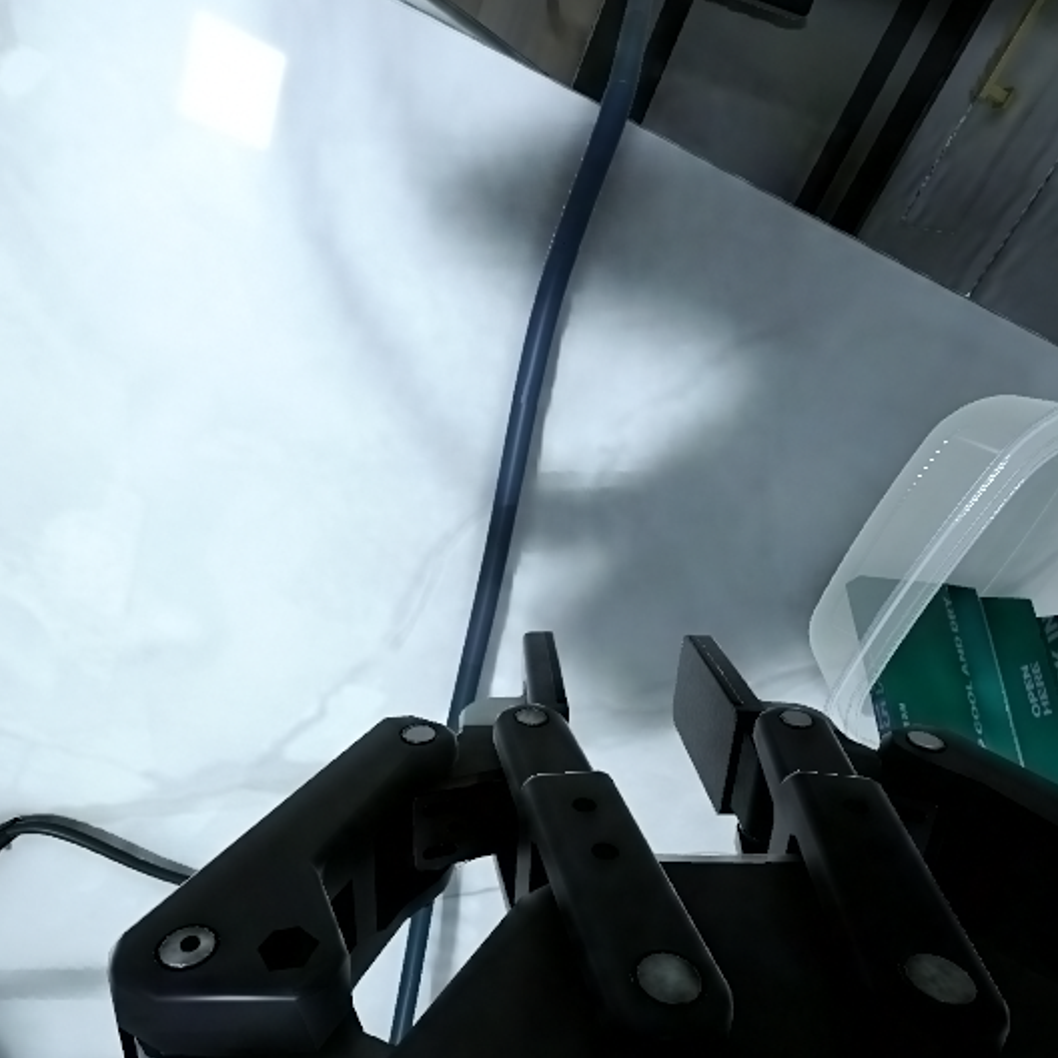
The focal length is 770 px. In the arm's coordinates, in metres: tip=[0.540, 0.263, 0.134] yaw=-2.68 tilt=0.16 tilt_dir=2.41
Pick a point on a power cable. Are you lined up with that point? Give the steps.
Power cable: at (612, 129)
Spot straight below the gripper: (538, 460)
Error right in the image ≈ 0.013 m
Error up in the image ≈ 0.104 m
Image right, in the arm's axes = (cos(yaw), sin(yaw)) = (cos(-2.68), sin(-2.68)) = (-0.895, -0.445)
Image up, in the arm's axes = (-sin(yaw), cos(yaw)) = (0.445, -0.895)
Move = error right × image right + error up × image up = 0.013 × (-0.895, -0.445) + 0.104 × (0.445, -0.895) = (0.035, -0.099) m
Target = tip + move = (0.540, 0.263) + (0.035, -0.099) = (0.575, 0.164) m
Distance to move = √(0.035² + (-0.099)²) = 0.105 m
Lined up (within 0.02 m)? 0.105 ≥ 0.02, so no
